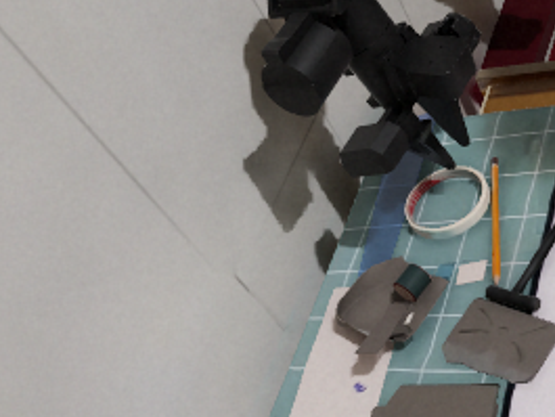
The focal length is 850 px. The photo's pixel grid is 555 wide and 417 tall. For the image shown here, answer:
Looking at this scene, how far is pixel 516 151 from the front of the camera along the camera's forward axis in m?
0.843

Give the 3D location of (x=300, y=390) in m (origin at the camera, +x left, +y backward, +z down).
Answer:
(-0.021, -0.773, 0.167)

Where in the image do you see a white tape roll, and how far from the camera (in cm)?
(455, 172), 85.6 cm

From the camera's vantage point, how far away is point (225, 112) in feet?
2.715

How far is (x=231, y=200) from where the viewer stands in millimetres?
828

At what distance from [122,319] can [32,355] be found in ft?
0.290

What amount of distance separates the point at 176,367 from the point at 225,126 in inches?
9.10

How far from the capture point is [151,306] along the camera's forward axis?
73.7cm

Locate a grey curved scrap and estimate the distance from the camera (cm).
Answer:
[373,290], 80.8 cm

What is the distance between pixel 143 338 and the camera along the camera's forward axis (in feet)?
2.387

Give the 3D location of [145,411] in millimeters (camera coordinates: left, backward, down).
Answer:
(109, -724, 171)

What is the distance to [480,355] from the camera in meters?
0.698

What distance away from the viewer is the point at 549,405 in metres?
0.636

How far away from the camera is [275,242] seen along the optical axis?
88.0 centimetres
